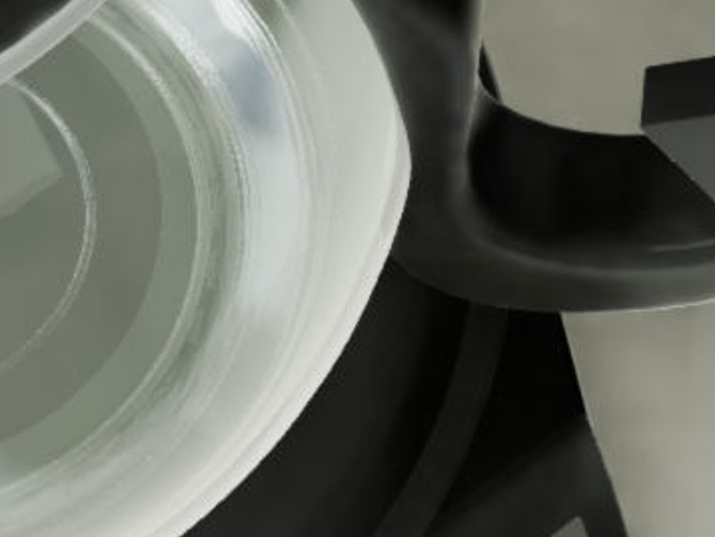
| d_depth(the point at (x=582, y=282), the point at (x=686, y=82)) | 0.100 metres. |
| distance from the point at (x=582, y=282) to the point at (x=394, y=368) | 0.041 metres. |
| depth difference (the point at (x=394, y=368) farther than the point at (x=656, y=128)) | 0.129 metres. |
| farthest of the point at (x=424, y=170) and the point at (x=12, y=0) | The point at (x=424, y=170). |
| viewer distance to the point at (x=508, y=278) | 0.376 metres. |
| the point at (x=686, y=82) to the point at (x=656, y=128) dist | 0.005 metres. |
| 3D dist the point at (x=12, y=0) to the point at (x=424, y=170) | 0.093 metres. |
